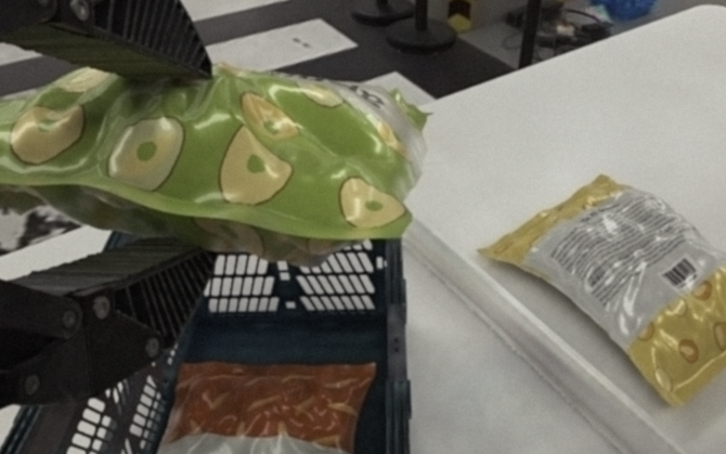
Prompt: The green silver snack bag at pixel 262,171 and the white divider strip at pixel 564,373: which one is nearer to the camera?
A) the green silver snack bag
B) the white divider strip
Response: A

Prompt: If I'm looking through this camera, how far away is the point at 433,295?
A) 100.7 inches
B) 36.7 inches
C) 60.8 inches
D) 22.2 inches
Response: D

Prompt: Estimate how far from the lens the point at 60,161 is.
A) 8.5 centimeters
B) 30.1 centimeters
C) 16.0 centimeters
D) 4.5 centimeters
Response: C

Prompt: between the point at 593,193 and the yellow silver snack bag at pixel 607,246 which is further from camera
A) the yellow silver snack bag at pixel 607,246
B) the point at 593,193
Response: B

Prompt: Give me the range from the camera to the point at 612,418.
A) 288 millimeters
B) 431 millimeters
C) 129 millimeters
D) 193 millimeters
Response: B

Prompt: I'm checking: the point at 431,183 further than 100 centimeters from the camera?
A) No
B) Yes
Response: A

